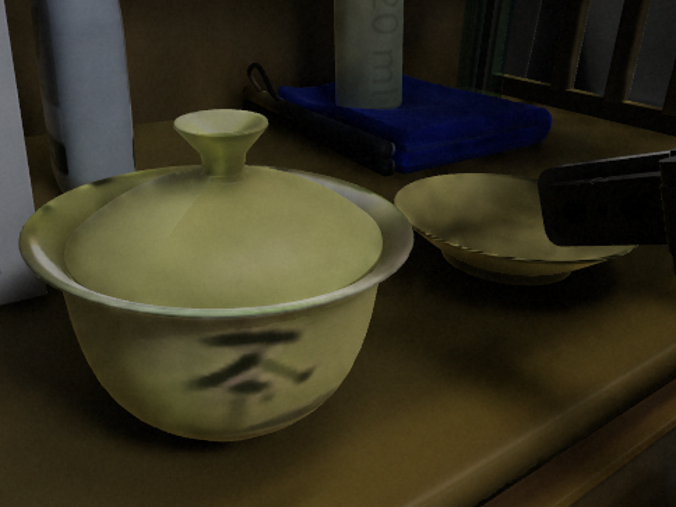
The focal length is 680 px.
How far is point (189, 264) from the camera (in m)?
0.135
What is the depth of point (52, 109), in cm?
29.7
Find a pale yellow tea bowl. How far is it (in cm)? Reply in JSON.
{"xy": [287, 359], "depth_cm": 14.0}
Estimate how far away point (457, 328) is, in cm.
22.6
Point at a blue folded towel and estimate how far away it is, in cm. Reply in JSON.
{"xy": [483, 127], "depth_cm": 39.7}
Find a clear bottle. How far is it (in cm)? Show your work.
Pixel: (493, 35)
Edge pixels: (462, 26), (511, 31)
Size in the image = √((511 - 462)² + (31 - 26)²) = 49 px
True size ≈ 3.5 cm
Depth = focal length · true size / size in the image = 680 · 3.5 / 49 = 48.6 cm
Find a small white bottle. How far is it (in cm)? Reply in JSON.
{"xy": [80, 77], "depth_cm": 28.5}
